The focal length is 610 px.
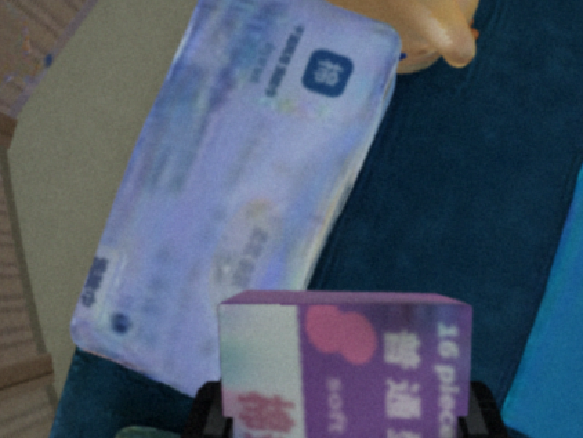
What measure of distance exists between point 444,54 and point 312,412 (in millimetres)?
194

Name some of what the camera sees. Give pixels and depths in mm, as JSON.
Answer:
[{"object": "light purple wipes pack", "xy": [242, 162], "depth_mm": 273}]

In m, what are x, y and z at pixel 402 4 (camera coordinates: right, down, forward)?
(0.050, -0.099, 0.265)

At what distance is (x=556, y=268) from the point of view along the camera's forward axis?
0.361m

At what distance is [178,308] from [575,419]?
0.266 m

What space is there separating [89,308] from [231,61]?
0.134m

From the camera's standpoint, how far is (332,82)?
274 mm

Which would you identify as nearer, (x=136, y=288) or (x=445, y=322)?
(x=445, y=322)

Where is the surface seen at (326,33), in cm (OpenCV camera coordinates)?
(1.6, -8.8, 27.7)

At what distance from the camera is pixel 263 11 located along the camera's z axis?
0.919ft

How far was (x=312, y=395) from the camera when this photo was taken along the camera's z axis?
0.487 ft

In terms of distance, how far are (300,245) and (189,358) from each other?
0.238ft

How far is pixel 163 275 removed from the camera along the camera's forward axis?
0.273 metres

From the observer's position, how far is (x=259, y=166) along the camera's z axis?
0.893ft

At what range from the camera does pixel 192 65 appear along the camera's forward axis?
0.281 m

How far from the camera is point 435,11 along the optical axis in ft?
0.850
